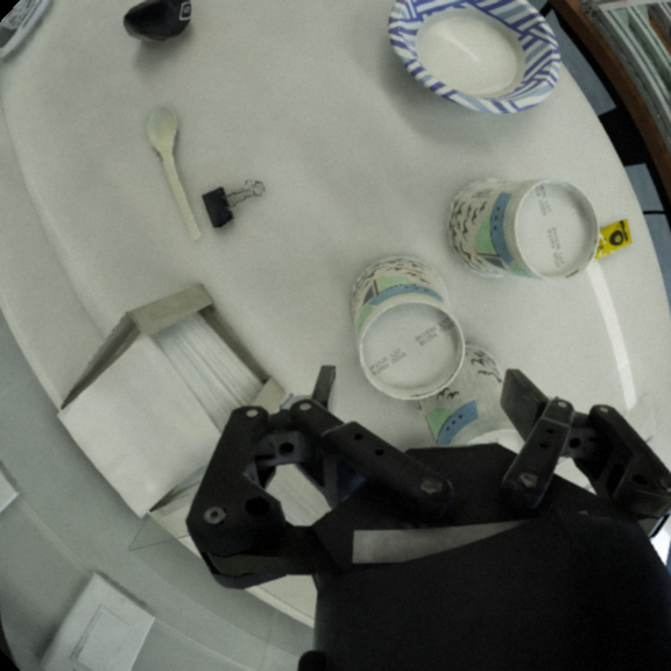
In the image from the wrist camera, what shift lines the gripper up on the napkin holder at (174, 311), in cm? Left 18.1 cm; up 1.7 cm
State the lateral offset of the spoon with respect to the gripper tips. Answer in cm. Left 23.4 cm
What lateral offset separates the spot at (111, 428) from the gripper's fingertips, in cm? Left 26.2 cm
Can you tell which is nearer the fingertips, the spot at (93, 435) or the black binder clip? The black binder clip
How far forward until the jaws are level with the spot at (111, 428), in cm? 3.1 cm
How far must I translate sideways so my jaws align with the coffee cup at (524, 217), in cm? Right 6.1 cm
In gripper-forward terms, how far away is the coffee cup at (524, 217) from the tips, in cm? 2.1 cm
Estimate the gripper-frame move that brings the fingertips to the spot at (266, 401). Answer in cm. Left 11.8 cm; down 7.2 cm; forward 8.9 cm
